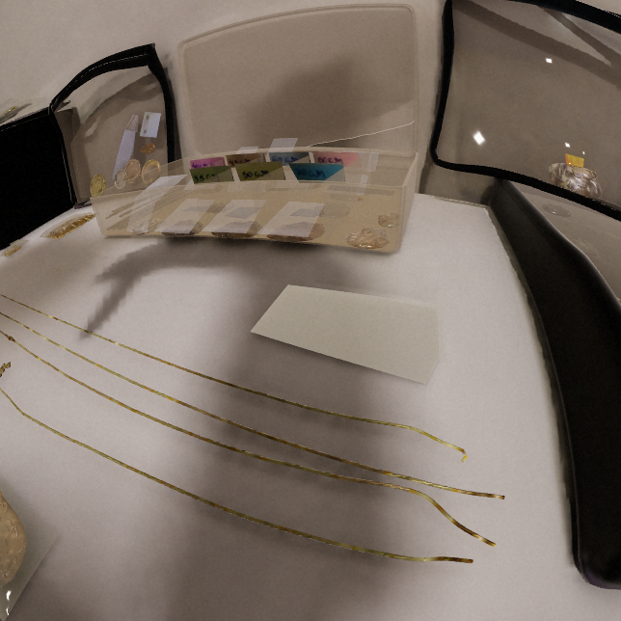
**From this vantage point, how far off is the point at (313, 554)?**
around 56 mm

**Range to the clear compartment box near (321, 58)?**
around 233 mm

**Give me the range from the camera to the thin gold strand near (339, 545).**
around 57 mm

